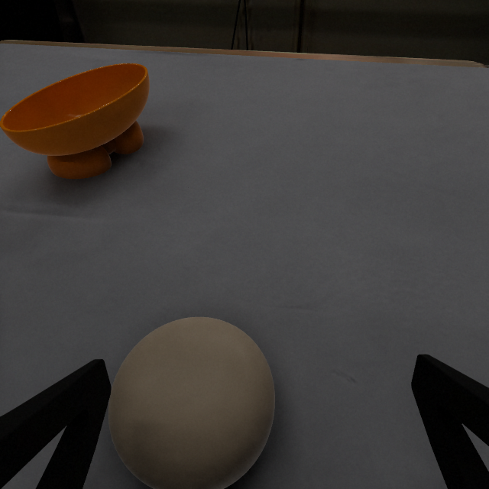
what correction lines the end effector up with point [186, 99]? horizontal and vertical
(Unit: centimetres) left: 7.5, up: 7.5
Estimate the camera's range to the orange bowl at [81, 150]. (Unit: centimetres) Number only. 26.3
Tell me the gap between the fingertips and point [383, 172]. (Unit: centimetres) Number only. 22.1
Left or right: where is the orange bowl relative to the jaws? left
how far point [102, 205] from gripper fingers
(Unit: centimetres) Number only. 20.4
how much further forward from the fingertips to point [186, 99]
(Unit: centimetres) Number only. 32.5
Should the gripper go up or down in the onboard camera view so it's aimed squarely at the orange bowl? up
